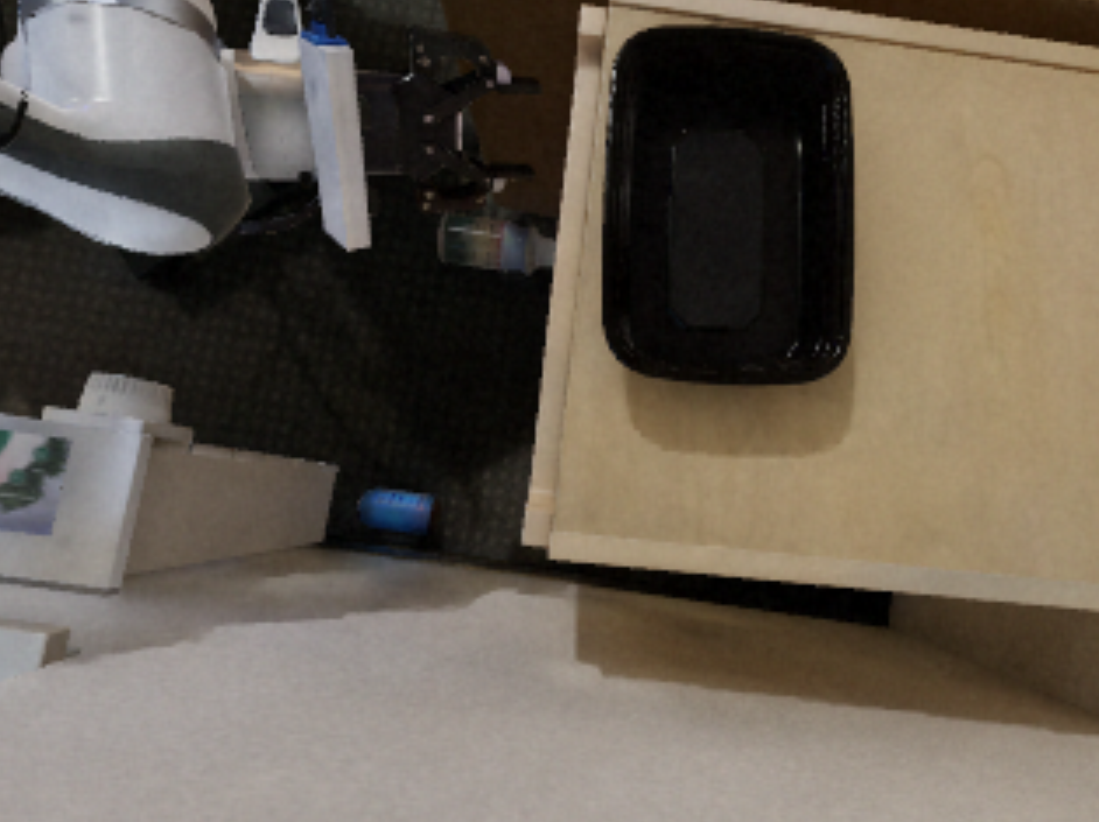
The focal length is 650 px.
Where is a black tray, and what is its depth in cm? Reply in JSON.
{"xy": [722, 274], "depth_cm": 43.0}
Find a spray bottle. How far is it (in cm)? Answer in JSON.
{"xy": [505, 239], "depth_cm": 109.5}
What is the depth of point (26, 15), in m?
0.352
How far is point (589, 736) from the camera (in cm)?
36.1
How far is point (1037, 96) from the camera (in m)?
0.462
